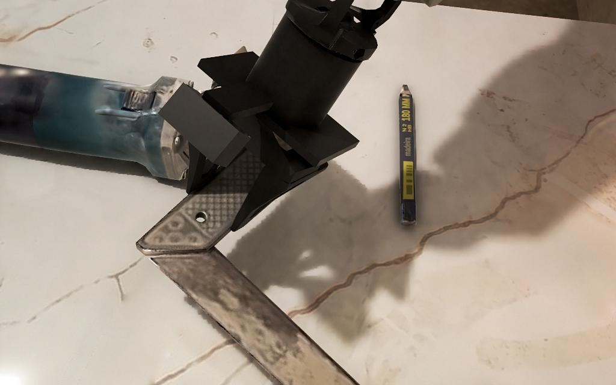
pixel column 117, row 130–pixel column 218, row 68 distance (cm) = 14.7
pixel column 384, row 109 camera range (cm) = 65.6
farthest of pixel column 426, row 107 and pixel column 175, row 110 = pixel column 426, row 107
depth offset pixel column 379, row 301 relative to pixel column 218, row 68 (cm) = 12.2
pixel column 569, row 303 camera depth (cm) = 58.0
